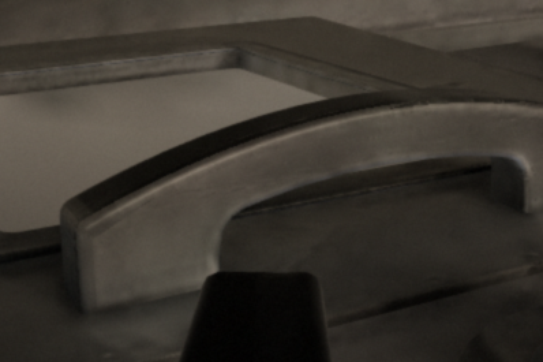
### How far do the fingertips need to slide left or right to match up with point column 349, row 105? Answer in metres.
Right by 0.015 m

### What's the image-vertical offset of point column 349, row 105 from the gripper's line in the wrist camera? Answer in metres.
Up by 0.008 m

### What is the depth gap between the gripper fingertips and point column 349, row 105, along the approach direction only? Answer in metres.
0.090 m

